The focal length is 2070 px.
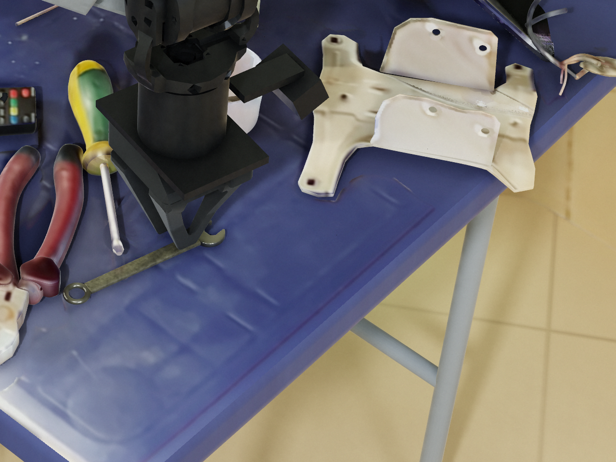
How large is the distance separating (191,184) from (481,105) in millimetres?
292

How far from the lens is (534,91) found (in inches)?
59.75

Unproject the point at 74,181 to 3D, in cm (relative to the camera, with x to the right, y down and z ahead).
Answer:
(-16.0, -3.4, 141.2)

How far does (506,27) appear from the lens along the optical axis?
5.047 ft

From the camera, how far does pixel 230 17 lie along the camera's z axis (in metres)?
1.239

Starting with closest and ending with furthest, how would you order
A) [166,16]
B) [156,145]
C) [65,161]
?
[166,16] → [156,145] → [65,161]

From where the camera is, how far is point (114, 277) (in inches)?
53.96

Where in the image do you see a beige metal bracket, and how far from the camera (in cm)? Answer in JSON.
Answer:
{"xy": [459, 133], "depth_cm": 143.9}

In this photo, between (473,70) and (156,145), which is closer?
(156,145)

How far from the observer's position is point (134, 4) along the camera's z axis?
1224mm

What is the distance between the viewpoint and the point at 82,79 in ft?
4.810

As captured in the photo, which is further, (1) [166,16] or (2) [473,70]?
(2) [473,70]

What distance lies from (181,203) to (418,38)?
10.26 inches

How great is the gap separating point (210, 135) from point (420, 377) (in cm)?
67.5

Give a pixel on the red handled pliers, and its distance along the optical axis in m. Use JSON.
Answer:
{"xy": [27, 160], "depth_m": 1.421}

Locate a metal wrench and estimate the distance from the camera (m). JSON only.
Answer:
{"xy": [111, 280], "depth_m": 1.369}

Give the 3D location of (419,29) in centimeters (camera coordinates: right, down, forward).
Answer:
(8.0, -14.4, 148.1)

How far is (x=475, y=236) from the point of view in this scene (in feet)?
5.767

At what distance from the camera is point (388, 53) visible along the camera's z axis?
1500mm

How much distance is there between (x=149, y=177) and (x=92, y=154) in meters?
0.113
